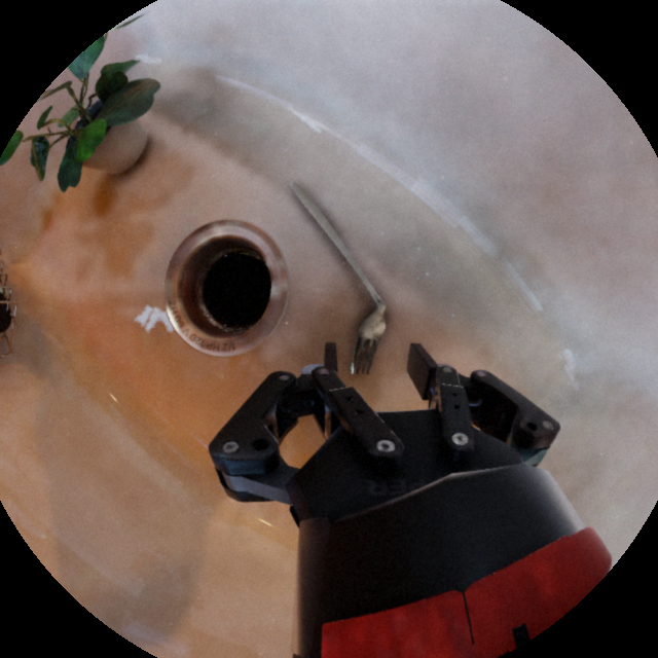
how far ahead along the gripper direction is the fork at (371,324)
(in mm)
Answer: 20 millimetres
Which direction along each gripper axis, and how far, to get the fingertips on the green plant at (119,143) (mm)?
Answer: 218 millimetres to the left, 188 millimetres up, 26 millimetres forward
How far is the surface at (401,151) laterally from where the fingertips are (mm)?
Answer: 26 millimetres to the right
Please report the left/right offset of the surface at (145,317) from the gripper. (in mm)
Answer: 198 millimetres to the left
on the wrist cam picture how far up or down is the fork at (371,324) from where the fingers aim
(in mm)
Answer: 15 millimetres up
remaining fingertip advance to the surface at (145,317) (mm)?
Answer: 32 millimetres
